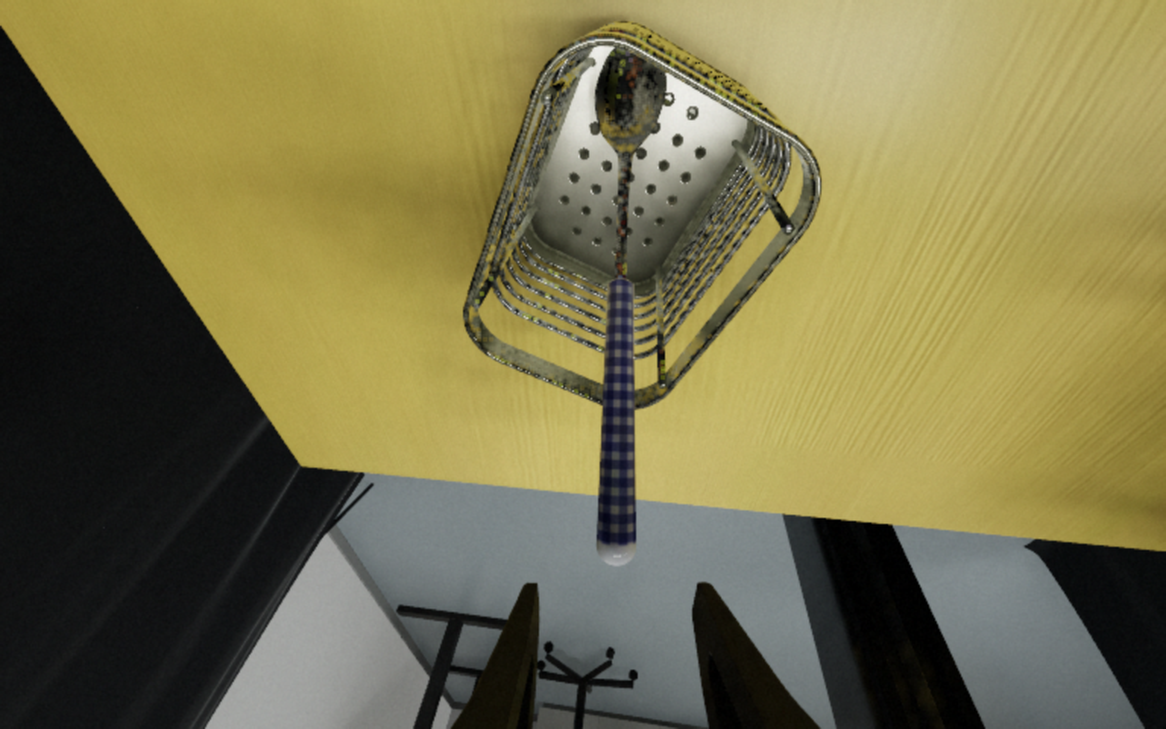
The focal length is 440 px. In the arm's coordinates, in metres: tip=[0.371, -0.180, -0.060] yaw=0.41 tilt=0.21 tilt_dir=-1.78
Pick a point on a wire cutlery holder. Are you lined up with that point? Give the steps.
Wire cutlery holder: pixel (700, 111)
Spot straight below the gripper: (623, 478)
Error right in the image ≈ 0.020 m
Error up in the image ≈ 0.087 m
Image right, in the arm's axes = (cos(yaw), sin(yaw)) = (cos(0.41), sin(0.41)) = (0.917, 0.399)
Image up, in the arm's axes = (-sin(yaw), cos(yaw)) = (-0.399, 0.917)
Move = error right · image right + error up · image up = 0.020 · (0.917, 0.399) + 0.087 · (-0.399, 0.917) = (-0.016, 0.088) m
Goal = tip + move = (0.371, -0.180) + (-0.016, 0.088) = (0.355, -0.092) m
Length of the move = √((-0.016)² + 0.088²) = 0.089 m
Lined up (within 0.02 m)? 0.089 ≥ 0.02, so no
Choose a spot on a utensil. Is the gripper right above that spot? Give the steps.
Utensil: pixel (626, 125)
Spot straight below the gripper: (623, 478)
Error right in the image ≈ -0.009 m
Error up in the image ≈ 0.085 m
Image right, in the arm's axes = (cos(yaw), sin(yaw)) = (cos(0.41), sin(0.41)) = (0.917, 0.399)
Image up, in the arm's axes = (-sin(yaw), cos(yaw)) = (-0.399, 0.917)
Move = error right · image right + error up · image up = -0.009 · (0.917, 0.399) + 0.085 · (-0.399, 0.917) = (-0.042, 0.074) m
Goal = tip + move = (0.371, -0.180) + (-0.042, 0.074) = (0.329, -0.106) m
Length of the move = √((-0.042)² + 0.074²) = 0.085 m
Lined up (within 0.02 m)? 0.085 ≥ 0.02, so no
